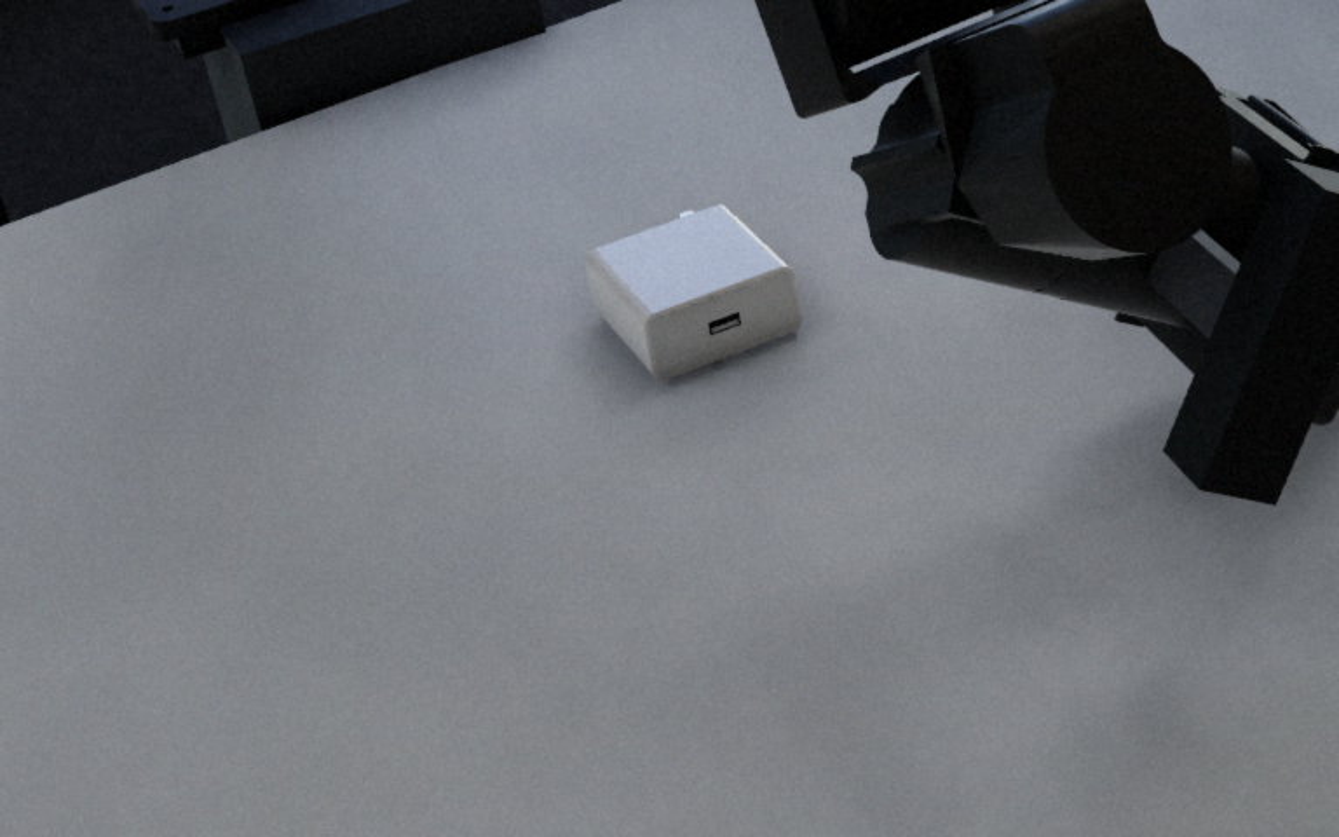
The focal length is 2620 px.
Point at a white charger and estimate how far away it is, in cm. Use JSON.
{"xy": [733, 286], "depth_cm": 93.2}
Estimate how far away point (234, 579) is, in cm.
88.1
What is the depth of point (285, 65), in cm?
117.9
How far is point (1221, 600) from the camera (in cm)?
78.1
